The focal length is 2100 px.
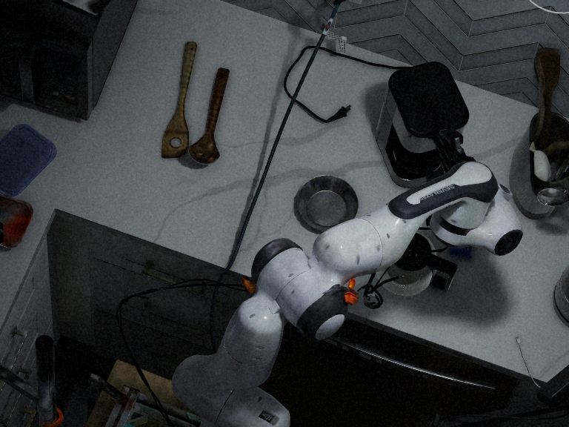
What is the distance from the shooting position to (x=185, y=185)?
15.125 feet

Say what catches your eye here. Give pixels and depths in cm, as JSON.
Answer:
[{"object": "silver dish", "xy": [319, 213], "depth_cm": 460.2}, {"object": "light wooden slotted spatula", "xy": [182, 131], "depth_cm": 466.0}]

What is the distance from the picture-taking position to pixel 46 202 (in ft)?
14.987

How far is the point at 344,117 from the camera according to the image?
471.4 centimetres

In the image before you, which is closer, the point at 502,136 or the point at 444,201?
the point at 444,201

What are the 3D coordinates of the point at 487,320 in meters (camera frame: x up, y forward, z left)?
(-0.230, 4.516, -0.437)

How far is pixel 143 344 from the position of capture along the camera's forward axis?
511.9cm

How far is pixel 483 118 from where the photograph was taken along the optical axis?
473.8cm

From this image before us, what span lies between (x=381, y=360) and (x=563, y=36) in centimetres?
80.0

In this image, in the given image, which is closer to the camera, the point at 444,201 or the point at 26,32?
the point at 444,201

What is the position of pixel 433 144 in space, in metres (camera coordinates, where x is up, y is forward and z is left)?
(0.146, 4.471, -0.316)

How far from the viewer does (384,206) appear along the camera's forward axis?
158.85 inches

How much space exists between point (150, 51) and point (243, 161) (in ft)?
1.138

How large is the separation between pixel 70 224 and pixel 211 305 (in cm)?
38.5

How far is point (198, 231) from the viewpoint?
456.3 centimetres

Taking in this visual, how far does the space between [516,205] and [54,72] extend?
105.5cm

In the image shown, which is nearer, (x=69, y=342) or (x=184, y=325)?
(x=184, y=325)

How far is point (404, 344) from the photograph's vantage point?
15.023 feet
